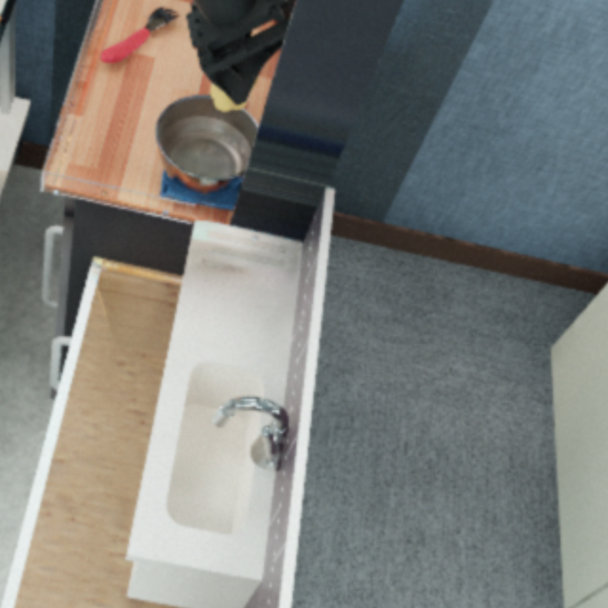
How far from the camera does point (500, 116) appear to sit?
1.59 meters

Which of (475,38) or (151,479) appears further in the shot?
(475,38)

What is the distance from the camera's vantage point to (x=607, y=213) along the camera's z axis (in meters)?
1.75

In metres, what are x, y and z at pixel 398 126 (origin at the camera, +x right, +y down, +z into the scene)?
(0.148, -0.281, 1.623)

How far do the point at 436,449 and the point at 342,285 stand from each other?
1.070ft

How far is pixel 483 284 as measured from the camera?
1883 mm

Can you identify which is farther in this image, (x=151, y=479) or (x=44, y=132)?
(x=44, y=132)

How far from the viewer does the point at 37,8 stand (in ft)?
4.87

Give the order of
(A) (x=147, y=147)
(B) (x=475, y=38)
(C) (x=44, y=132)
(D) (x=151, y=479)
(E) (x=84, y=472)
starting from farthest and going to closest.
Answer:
(C) (x=44, y=132), (B) (x=475, y=38), (A) (x=147, y=147), (E) (x=84, y=472), (D) (x=151, y=479)

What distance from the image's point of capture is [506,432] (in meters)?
1.73

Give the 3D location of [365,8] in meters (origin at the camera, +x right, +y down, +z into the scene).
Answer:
(0.052, -0.247, 0.851)

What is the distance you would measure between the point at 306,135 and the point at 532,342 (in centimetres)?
96.8

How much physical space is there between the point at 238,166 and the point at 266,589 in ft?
1.57

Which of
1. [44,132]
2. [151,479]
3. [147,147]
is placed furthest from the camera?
[44,132]

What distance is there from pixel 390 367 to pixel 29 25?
0.80 m

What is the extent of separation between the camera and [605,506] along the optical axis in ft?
4.84

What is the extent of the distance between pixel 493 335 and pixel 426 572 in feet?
1.50

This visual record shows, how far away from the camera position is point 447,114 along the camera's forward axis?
5.225 ft

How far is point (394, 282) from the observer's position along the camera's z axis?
183.8 centimetres

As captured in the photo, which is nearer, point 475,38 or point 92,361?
point 92,361

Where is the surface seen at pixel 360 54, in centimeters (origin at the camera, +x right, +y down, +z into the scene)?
(4.9, -21.9, 89.4)

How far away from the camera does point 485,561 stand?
1599mm

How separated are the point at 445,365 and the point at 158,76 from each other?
793 millimetres
